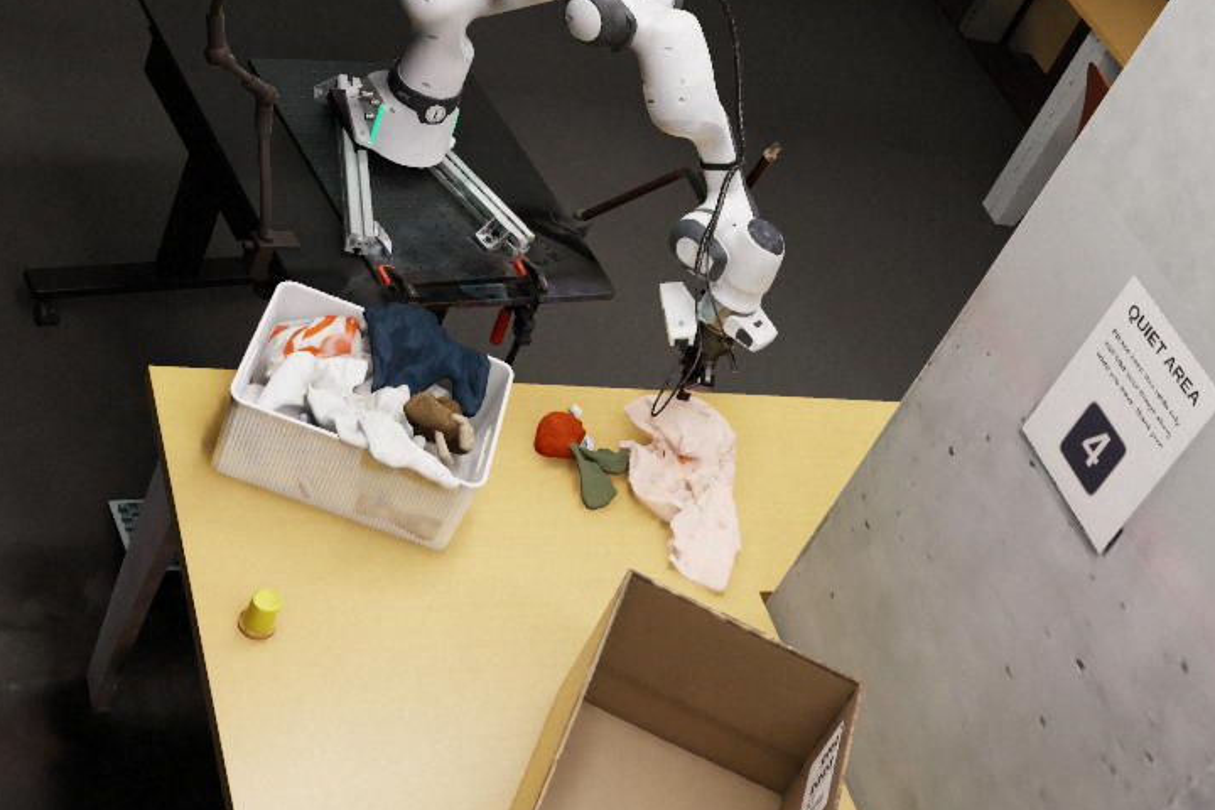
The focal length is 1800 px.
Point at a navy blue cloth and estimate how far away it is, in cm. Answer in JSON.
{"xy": [392, 333], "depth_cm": 273.5}
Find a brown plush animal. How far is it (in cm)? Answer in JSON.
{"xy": [439, 422], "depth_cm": 257.6}
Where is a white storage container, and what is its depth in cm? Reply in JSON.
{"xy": [338, 468], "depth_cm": 257.3}
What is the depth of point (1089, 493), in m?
2.284
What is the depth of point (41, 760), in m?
2.986
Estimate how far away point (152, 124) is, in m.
4.337
